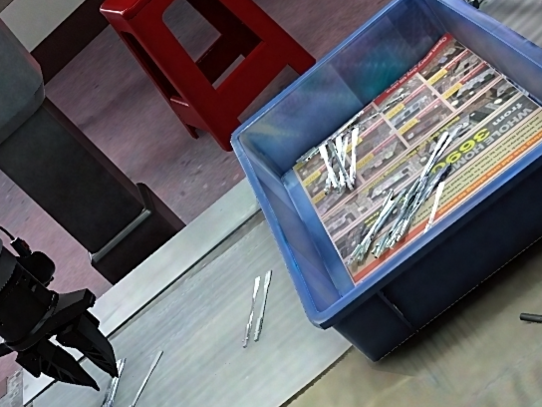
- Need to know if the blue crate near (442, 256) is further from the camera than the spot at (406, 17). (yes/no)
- No.
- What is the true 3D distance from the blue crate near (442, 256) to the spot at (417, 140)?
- 0.27 meters.
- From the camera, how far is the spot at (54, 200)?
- 1.53 meters.
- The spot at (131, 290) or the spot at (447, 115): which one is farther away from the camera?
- The spot at (131, 290).
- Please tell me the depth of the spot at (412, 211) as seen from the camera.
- 1.10 meters.
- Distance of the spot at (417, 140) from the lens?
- 1.20 meters.
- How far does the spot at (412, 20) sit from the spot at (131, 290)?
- 0.46 meters.
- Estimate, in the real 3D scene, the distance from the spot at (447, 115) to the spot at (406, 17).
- 0.16 meters.
